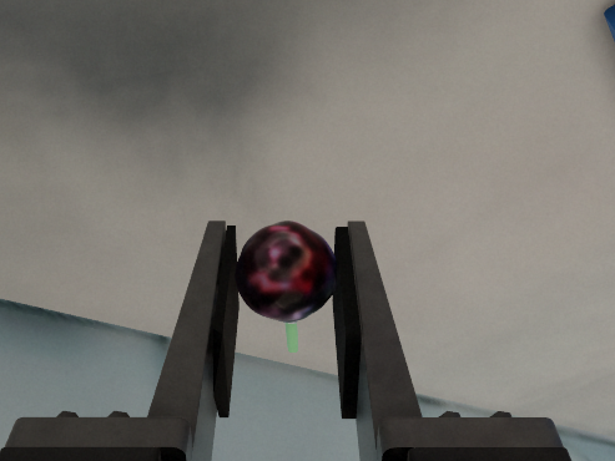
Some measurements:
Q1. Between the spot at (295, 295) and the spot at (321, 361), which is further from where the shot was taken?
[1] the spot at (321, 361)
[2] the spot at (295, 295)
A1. 1

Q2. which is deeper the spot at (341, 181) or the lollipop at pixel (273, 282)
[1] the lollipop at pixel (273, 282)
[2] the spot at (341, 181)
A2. 2

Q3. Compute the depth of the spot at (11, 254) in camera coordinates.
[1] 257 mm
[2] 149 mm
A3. 1

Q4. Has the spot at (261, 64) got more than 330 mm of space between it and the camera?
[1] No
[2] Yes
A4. 1

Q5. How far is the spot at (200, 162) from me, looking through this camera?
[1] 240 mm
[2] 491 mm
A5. 1

